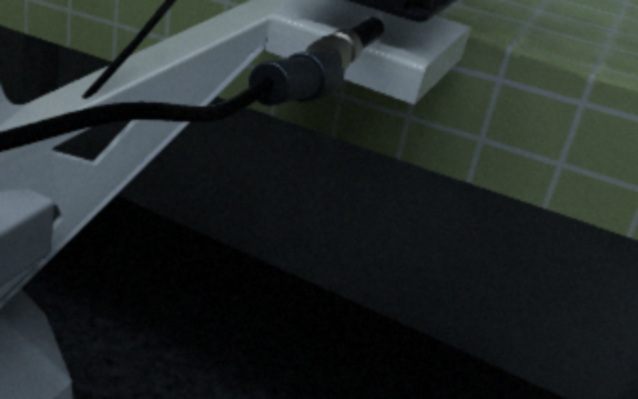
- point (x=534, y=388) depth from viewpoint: 1.32 m
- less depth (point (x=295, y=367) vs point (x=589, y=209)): Point (x=589, y=209)
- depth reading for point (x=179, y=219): 1.49 m
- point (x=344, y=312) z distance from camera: 1.40 m
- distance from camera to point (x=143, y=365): 1.27 m
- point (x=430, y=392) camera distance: 1.37 m
